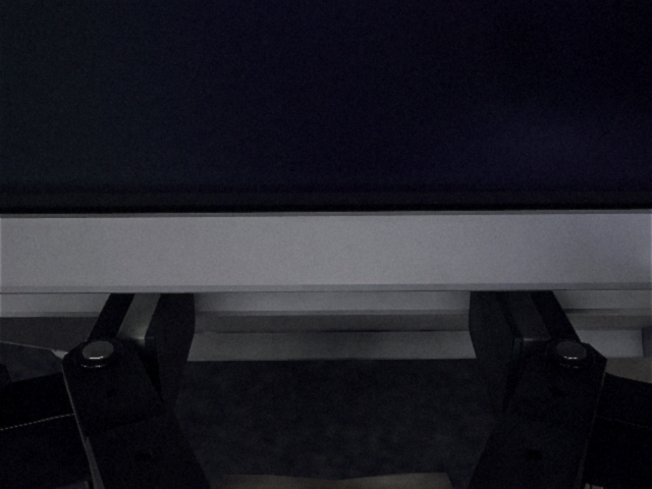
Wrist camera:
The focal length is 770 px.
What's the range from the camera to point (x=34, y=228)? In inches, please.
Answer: approx. 5.4 in
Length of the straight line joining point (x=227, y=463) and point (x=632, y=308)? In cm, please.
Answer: approx. 86.5 cm
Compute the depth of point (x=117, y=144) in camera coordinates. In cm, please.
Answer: approx. 15.5 cm
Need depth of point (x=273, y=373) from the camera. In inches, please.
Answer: approx. 39.3 in
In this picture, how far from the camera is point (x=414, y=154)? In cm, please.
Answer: approx. 15.3 cm
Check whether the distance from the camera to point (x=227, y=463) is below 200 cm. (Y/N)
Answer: Y
